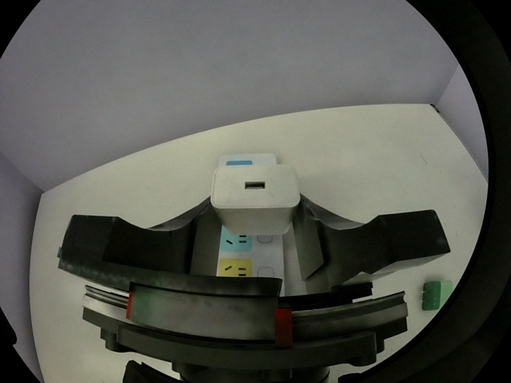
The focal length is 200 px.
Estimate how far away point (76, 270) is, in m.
0.031
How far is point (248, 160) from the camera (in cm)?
25.8
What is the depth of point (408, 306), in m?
0.177
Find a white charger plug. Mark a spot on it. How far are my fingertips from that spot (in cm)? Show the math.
Where the fingertips would meet: at (255, 189), depth ≈ 14.7 cm
White charger plug: at (260, 194), depth ≈ 11.9 cm
Ahead = object depth - fingertip depth = 11.9 - 14.7 = -2.8 cm
Right of the fingertips ≈ 0.3 cm
Down from the fingertips ≈ 0.3 cm
Total distance = √(ahead² + right² + down²) = √((-2.8)² + 0.3² + 0.3²) = 2.8 cm
